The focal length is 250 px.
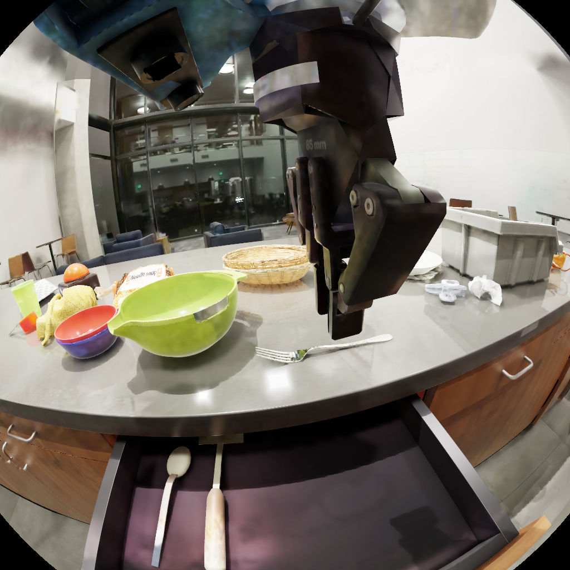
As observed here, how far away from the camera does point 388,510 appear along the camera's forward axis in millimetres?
200

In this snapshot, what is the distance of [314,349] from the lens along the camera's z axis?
1.105ft

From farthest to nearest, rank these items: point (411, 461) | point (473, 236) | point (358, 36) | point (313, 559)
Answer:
point (473, 236)
point (411, 461)
point (313, 559)
point (358, 36)

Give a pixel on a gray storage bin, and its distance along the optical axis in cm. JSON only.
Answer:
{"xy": [511, 263], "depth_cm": 42.6}

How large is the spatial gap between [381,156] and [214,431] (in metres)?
0.307

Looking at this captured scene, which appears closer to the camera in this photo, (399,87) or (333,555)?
(399,87)

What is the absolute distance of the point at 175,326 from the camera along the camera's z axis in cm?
27.7

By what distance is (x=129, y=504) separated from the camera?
20.2cm

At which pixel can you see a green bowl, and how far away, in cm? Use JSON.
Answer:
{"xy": [175, 306], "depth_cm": 43.8}

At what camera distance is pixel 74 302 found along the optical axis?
1.397 ft

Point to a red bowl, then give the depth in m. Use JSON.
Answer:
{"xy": [79, 320], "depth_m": 0.393}

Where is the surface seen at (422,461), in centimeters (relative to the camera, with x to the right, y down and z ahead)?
(19.3, 24.7, 25.4)

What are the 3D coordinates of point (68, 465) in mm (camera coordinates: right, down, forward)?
(-464, 386, 293)

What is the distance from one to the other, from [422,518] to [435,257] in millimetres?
630

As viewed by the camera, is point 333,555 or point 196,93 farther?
point 333,555

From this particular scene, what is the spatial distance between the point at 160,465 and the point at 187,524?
0.354 feet

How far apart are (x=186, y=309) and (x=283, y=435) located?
10.99 inches

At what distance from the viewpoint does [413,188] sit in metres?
0.069

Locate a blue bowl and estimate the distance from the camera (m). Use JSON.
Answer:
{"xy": [92, 348], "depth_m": 0.326}

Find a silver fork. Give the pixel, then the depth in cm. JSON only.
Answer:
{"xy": [380, 338], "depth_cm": 35.4}

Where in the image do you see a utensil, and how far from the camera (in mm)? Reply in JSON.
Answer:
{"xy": [217, 508], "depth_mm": 207}

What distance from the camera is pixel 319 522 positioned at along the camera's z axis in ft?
0.657

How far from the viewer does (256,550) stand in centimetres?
16.8
